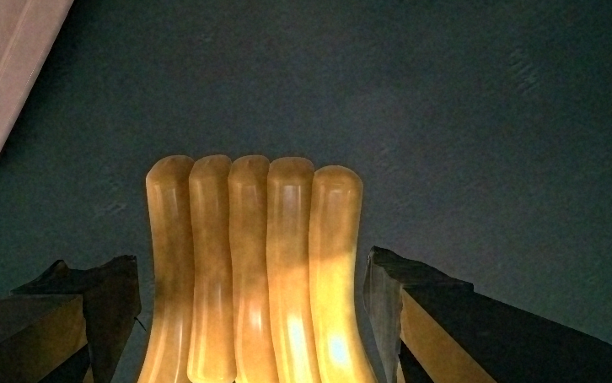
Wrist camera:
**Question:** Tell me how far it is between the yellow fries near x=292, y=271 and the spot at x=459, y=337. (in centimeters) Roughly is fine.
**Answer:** 5

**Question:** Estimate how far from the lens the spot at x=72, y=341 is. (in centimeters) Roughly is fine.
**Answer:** 11

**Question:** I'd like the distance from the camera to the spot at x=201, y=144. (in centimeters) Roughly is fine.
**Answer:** 20

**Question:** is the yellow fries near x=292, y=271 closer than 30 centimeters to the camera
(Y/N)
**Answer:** Y

